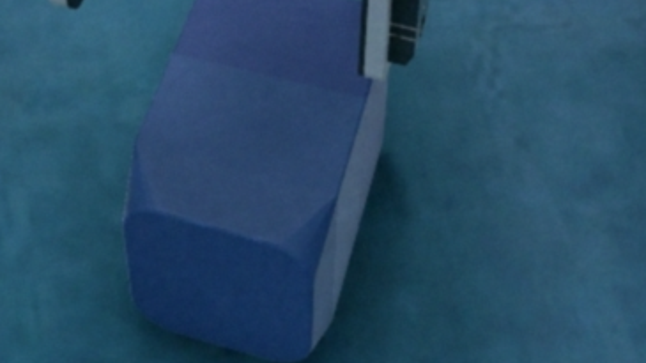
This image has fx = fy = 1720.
Query: depth of the blue block at [227, 193]
Result: Approximately 48.1 centimetres
Query: Could you estimate how far the spot at pixel [287, 34] is from the camera?
Result: Approximately 51.5 centimetres
Query: How far is the spot at pixel [82, 87] located from the blue block at [227, 193]?
Result: Approximately 12.6 centimetres
Query: Estimate the camera's range to the spot at pixel [11, 307].
Result: Approximately 53.6 centimetres
Query: I'm wondering how far the spot at pixel [280, 110] is from the spot at pixel [46, 280].
Result: Approximately 10.1 centimetres
Query: Tell me if the spot at pixel [280, 110] is farther away than the spot at pixel [82, 87].
Result: No
Query: Tell me the distance between the camera and the spot at pixel [46, 280].
Result: Approximately 54.2 centimetres
